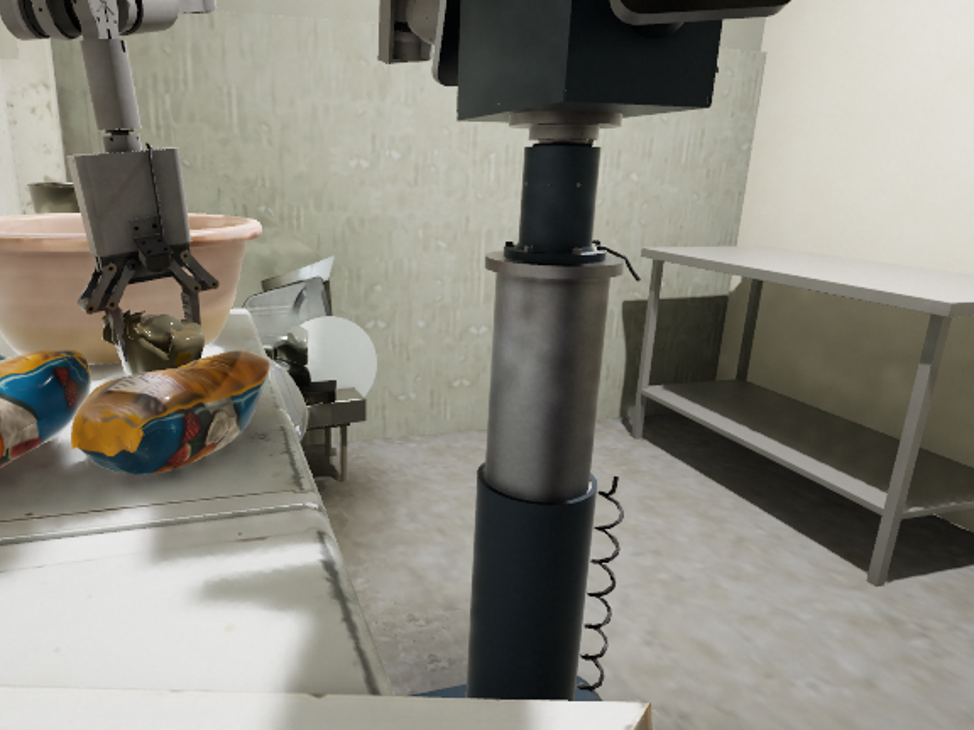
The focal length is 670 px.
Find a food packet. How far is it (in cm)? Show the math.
Location: (161, 433)
Endpoints: (71, 442), (261, 396)
Span in the image = sqrt((261 - 71)**2 + (442 - 396)**2) = 195 px
True span ~ 16.5 cm
Depth = focal length * true span / span in the image = 670 * 16.5 / 195 = 56.7 cm
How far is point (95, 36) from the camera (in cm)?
59.7
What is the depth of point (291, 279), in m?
2.614
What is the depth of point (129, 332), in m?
0.675
